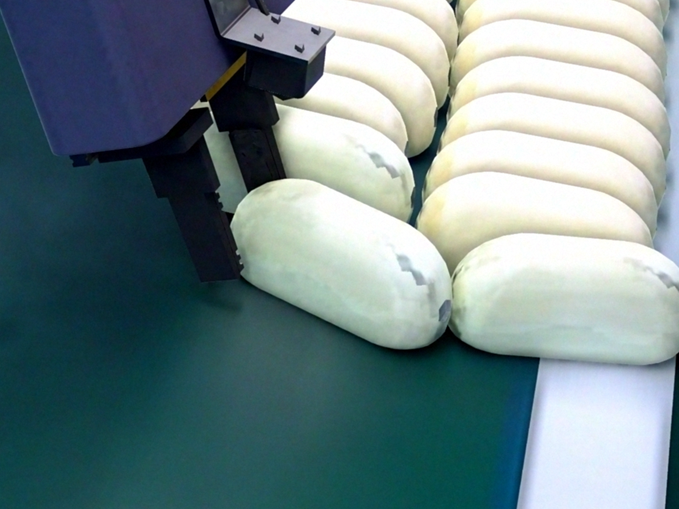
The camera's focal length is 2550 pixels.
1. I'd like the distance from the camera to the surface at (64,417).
approx. 900 millimeters
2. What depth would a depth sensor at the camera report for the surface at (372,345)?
approx. 961 millimeters
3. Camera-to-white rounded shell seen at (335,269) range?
approx. 954 millimeters
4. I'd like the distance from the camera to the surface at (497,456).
approx. 913 millimeters
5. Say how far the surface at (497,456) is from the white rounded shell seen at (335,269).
approx. 98 millimeters
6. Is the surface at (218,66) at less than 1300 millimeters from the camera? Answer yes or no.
yes
